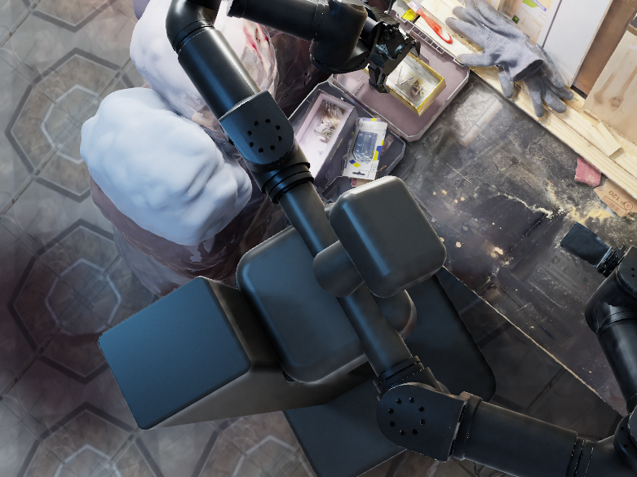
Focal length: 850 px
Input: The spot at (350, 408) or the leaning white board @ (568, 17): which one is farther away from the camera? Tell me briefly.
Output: Probably the spot at (350, 408).
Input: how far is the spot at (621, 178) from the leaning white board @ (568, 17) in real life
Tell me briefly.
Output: It's about 0.34 meters.
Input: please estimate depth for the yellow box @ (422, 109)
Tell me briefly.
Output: That's 1.74 meters.
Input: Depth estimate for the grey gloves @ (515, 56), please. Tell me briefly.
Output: It's roughly 1.70 meters from the lens.
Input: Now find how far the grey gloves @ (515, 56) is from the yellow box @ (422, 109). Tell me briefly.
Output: 0.21 meters or so.
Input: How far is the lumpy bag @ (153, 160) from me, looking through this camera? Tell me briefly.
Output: I'd say 1.65 meters.
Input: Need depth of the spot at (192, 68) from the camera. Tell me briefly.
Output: It's roughly 1.34 meters from the lens.
